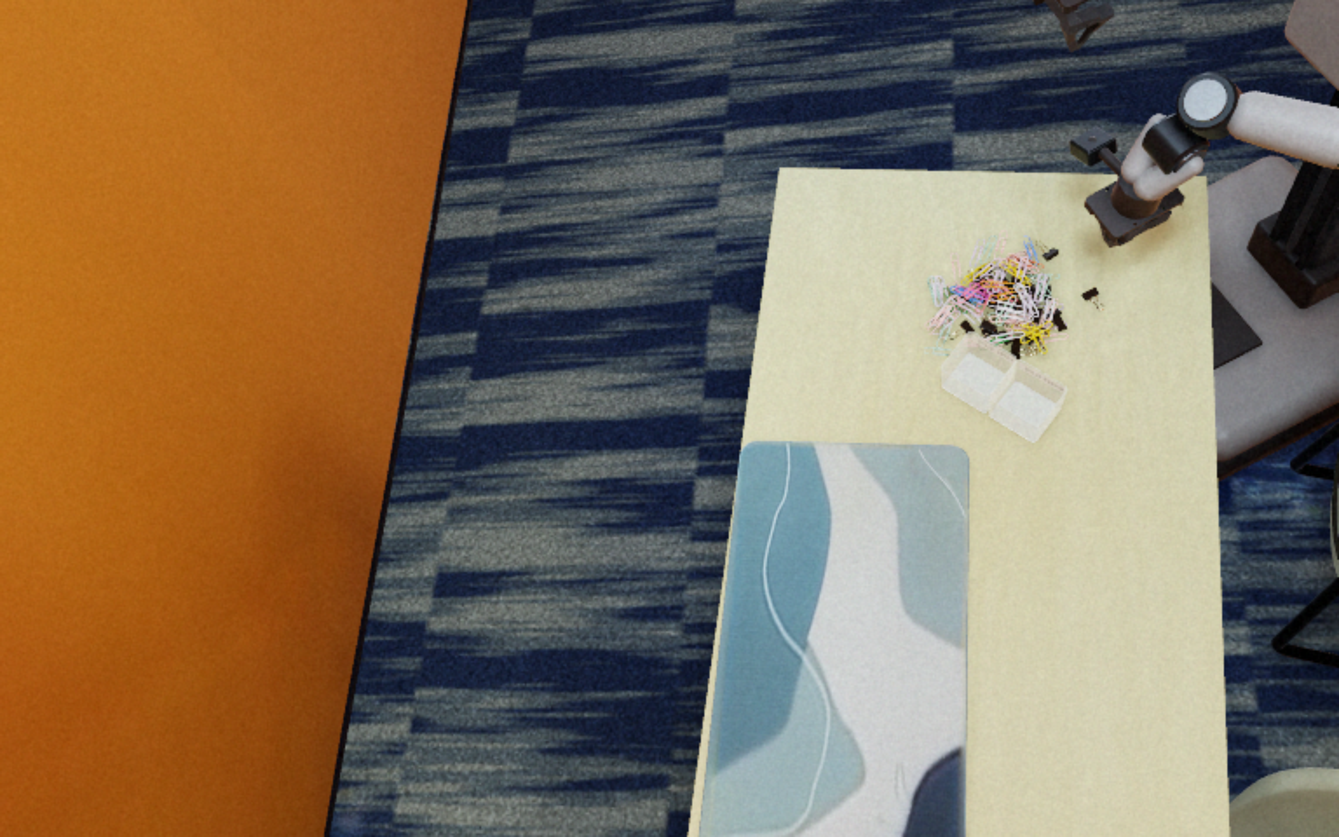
Please identify which of the furniture at (1280, 637) and the clear container is nearest the camera.
Options: the clear container | the furniture
the clear container
How far should the jaws open to grab the clear container?
Options: 0.12 m | 0.08 m | 0.19 m | 0.31 m
0.08 m
What's the biggest dimension of the clear container?
Options: 0.15 m | 0.10 m
0.15 m
